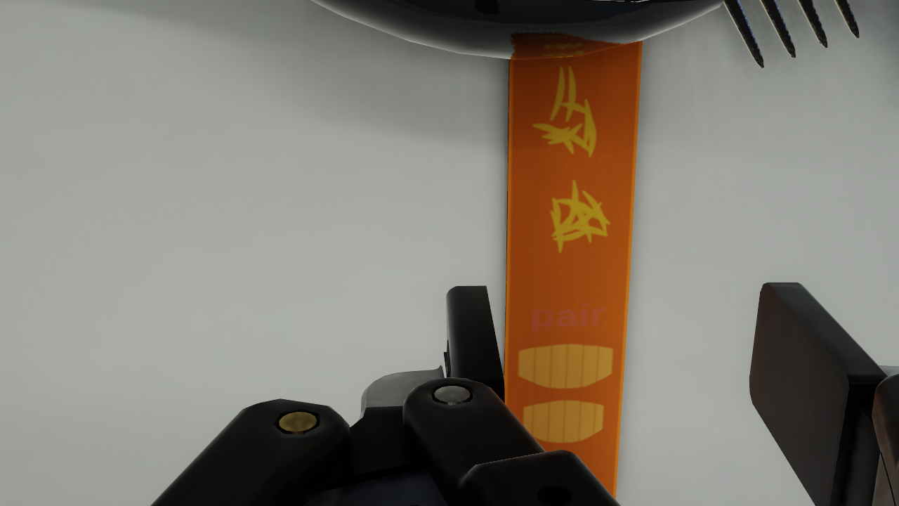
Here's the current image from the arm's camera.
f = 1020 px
What horizontal-and-vertical displacement aligns the gripper with the metal fork at 746,33? I need it in millimetres. Answer in a sentence. -> The lateral and vertical move bringing the gripper in line with the metal fork at 746,33 is 26mm right and 46mm up.
Looking at this photo, what's the depth of the metal fork at 746,33? I need it in millimetres. Tell me briefly. -> The depth of the metal fork at 746,33 is 186mm.
What vertical correction in the tool frame aligns the tool tip with point 754,46? I need it in millimetres. Answer in a sentence. -> In the end effector frame, the vertical misalignment between the approach axis and point 754,46 is 44mm up.
how do i move the hand so it points straight at point 651,42, left/right and up/down
I need it in millimetres. Answer in a sentence. -> The planar move that aligns the end effector with point 651,42 is 14mm right and 41mm up.
how far is point 877,57 away from the gripper tips
I need it in millimetres. Tell me briefly. -> The distance from the fingertips to point 877,57 is 87mm.
Side offset from my fingertips to point 754,46? I need it in millimetres. Answer in a sentence. -> The side-to-side move that centers the gripper on point 754,46 is 28mm right.
Along the gripper's forward direction, how far do the fingertips have left to point 651,42? I need it in millimetres. Answer in a sentence. -> Moving straight along its axis, the tool tip reaches the level of point 651,42 after 50mm.
